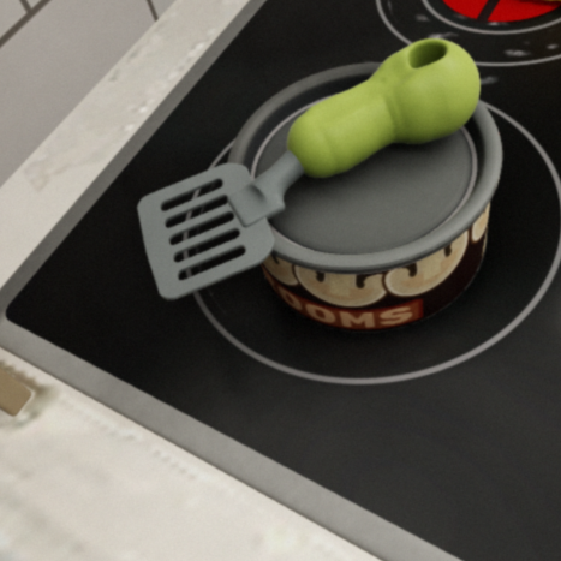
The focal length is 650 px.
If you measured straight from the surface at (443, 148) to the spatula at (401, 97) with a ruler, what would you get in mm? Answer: 21 mm
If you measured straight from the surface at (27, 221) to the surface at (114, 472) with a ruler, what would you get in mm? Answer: 99 mm
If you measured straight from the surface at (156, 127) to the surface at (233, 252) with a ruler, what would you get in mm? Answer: 66 mm
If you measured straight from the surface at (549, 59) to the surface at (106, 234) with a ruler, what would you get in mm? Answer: 154 mm
